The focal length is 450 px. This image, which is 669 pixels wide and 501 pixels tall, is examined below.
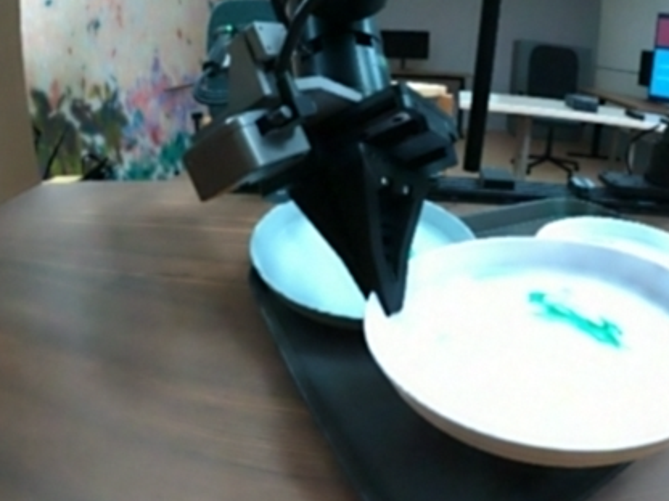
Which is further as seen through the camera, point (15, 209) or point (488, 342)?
point (15, 209)

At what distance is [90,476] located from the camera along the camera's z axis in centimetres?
19.4

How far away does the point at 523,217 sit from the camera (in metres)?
0.47

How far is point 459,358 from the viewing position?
7.64 inches

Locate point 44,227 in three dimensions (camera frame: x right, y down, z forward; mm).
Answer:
(-394, -27, 518)

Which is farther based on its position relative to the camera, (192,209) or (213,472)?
(192,209)

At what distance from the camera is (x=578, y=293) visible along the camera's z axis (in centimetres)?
23.4

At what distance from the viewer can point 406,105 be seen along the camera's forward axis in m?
0.19

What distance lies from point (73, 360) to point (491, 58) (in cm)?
54.3

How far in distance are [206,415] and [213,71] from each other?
1029 mm

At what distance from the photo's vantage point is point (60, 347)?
29.3 cm

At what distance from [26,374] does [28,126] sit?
611 mm

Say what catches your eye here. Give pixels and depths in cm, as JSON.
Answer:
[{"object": "plate", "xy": [481, 328], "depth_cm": 21.4}]

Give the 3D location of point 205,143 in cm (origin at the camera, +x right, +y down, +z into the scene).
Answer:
(-5.3, -4.2, 17.3)

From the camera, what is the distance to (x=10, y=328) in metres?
0.31

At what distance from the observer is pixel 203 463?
20.7cm

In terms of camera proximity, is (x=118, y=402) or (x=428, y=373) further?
(x=118, y=402)

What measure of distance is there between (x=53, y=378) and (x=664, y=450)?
0.38 metres
